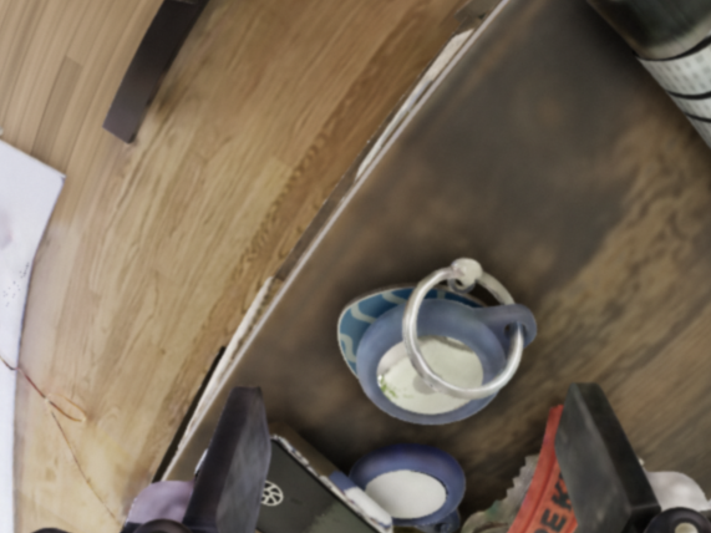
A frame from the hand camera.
(1) Sideways adjustment for pixel (620, 46)?
A. right by 44mm
B. left by 44mm
Solution: A.
(2) whats the distance to pixel (660, 371) from the gripper fingers
A. 78mm
B. 36mm
Solution: A.
(3) Identify whether the end effector should move up or down in the wrist image to point at pixel (620, 46).
A. down
B. up
Solution: B.
